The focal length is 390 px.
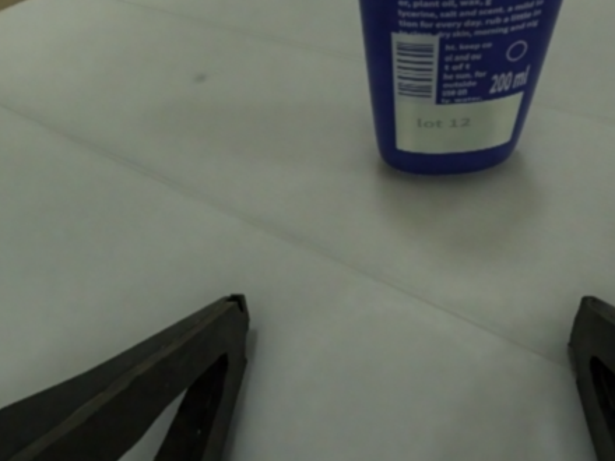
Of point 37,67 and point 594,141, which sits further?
point 37,67

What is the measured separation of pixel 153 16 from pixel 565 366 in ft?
0.91

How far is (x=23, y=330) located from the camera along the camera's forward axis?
131 mm

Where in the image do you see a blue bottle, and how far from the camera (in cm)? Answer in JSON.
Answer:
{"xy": [440, 94], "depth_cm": 10.0}

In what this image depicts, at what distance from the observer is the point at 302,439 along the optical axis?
3.69 inches

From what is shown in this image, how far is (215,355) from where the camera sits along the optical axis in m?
0.09

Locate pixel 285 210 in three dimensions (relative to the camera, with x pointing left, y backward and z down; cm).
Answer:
(0.5, -13.6, -0.7)

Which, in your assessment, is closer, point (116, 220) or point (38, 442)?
point (38, 442)

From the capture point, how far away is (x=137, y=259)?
0.14m

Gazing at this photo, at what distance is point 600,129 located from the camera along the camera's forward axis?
0.13m

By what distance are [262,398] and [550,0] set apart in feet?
0.39

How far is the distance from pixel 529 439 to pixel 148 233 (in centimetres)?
12.7

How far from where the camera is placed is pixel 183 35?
0.753 ft

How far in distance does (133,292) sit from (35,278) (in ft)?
0.11

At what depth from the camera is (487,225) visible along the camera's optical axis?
0.11 m

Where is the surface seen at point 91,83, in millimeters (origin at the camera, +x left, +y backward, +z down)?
(101, -213, -73)

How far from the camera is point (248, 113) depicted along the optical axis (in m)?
0.17
